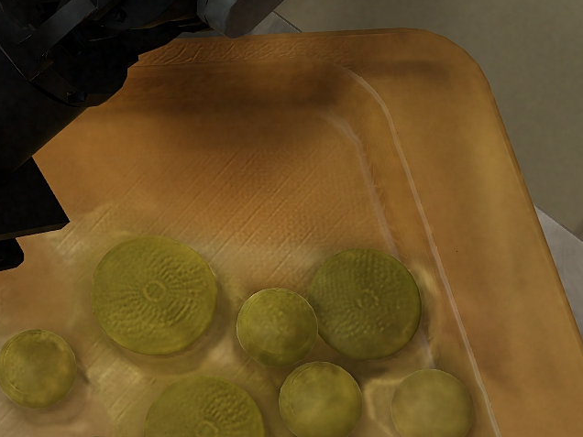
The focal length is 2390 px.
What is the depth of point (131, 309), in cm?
102.0
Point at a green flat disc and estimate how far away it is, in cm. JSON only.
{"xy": [385, 320], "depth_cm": 102.7}
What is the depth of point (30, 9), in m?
0.911
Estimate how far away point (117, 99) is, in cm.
105.6
